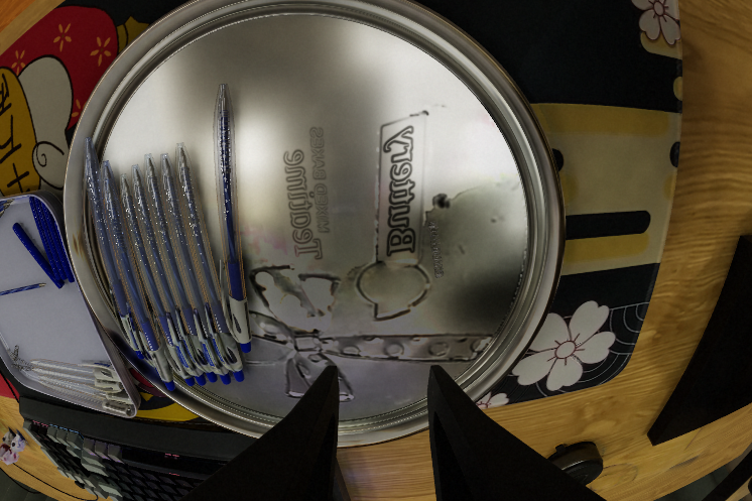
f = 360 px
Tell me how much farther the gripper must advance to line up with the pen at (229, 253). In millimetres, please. About 56 millimetres
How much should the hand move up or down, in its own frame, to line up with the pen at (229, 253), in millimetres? Up 19 millimetres
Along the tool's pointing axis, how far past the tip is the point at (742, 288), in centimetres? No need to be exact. About 5 centimetres
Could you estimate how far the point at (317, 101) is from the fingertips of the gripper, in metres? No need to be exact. About 0.11 metres
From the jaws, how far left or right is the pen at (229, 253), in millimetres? Left 69 millimetres
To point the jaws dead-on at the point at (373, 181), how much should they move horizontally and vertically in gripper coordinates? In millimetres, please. Left 4 millimetres, up 47 millimetres
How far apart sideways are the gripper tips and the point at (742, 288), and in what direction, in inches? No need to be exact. Right 10 inches
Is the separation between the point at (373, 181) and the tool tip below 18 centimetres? Yes
